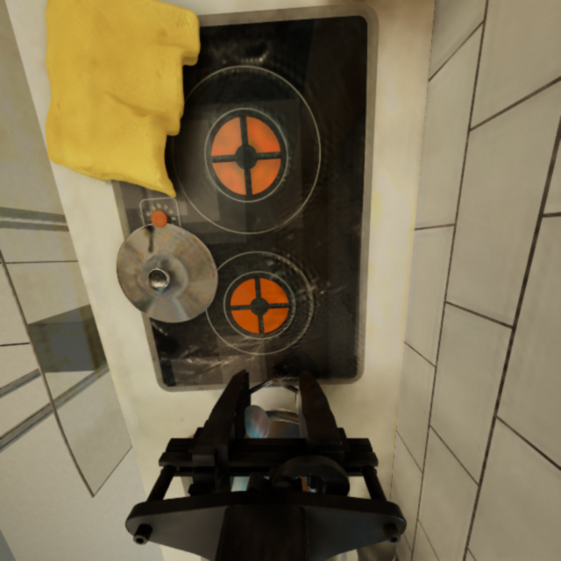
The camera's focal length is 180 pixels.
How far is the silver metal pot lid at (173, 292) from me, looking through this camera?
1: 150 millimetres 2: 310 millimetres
1
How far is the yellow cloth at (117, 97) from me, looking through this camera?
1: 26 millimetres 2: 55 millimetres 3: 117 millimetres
3
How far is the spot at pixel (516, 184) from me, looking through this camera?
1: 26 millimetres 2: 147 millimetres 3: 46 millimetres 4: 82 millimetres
4
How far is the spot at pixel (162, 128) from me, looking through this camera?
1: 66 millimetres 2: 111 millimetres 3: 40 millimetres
2
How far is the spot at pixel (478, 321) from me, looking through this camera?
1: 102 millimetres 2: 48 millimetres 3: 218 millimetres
1
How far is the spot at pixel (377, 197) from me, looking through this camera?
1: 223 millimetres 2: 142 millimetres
2
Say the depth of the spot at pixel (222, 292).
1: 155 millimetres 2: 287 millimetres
1
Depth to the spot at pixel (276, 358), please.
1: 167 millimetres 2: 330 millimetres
1
